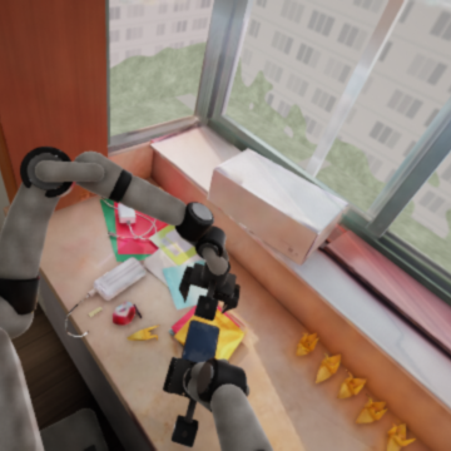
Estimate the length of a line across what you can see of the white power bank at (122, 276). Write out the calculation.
Actual span ≈ 15.3 cm
Edges: (99, 292), (141, 263)
Apparent span = sqrt((141 - 99)^2 + (292 - 263)^2) = 51 px
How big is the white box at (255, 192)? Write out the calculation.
Actual span ≈ 37.5 cm
Edges: (215, 167), (328, 237)
Apparent span = sqrt((328 - 215)^2 + (237 - 167)^2) = 133 px
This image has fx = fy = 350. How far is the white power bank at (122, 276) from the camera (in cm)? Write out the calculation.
Distance from the camera = focal length * actual span / apparent span = 350 * 15.3 / 51 = 105.0 cm
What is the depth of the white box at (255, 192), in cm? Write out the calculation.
Distance from the camera = focal length * actual span / apparent span = 350 * 37.5 / 133 = 98.7 cm
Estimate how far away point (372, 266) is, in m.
0.994
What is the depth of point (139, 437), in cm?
106.2
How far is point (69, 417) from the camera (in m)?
1.268
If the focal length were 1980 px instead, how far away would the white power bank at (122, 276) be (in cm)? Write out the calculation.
Distance from the camera = focal length * actual span / apparent span = 1980 * 15.3 / 51 = 594.0 cm
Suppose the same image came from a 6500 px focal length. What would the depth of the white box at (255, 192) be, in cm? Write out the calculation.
Distance from the camera = focal length * actual span / apparent span = 6500 * 37.5 / 133 = 1832.7 cm
